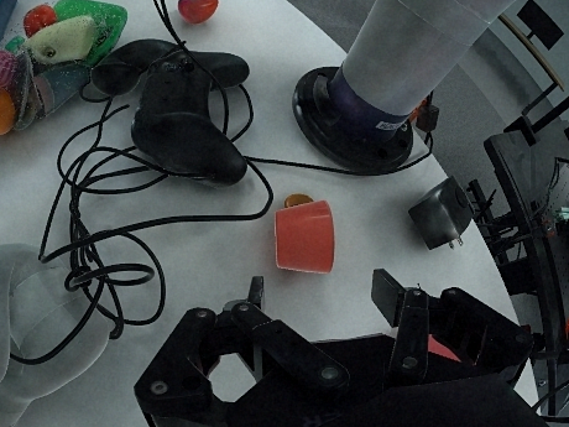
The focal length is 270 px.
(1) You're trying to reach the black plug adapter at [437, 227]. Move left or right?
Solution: right
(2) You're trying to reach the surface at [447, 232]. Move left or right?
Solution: right
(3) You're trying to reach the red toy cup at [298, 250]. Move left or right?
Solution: left
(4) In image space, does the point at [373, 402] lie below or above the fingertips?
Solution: below
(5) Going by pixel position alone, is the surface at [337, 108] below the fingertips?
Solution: no
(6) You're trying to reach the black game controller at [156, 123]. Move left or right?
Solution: left
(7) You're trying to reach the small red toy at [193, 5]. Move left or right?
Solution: left
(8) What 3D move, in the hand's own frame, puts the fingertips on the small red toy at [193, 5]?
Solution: 13.5 cm to the left; 30.2 cm up; 16.3 cm forward
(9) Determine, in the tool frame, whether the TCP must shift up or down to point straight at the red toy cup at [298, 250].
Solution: up
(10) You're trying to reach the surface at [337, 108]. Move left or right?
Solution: right
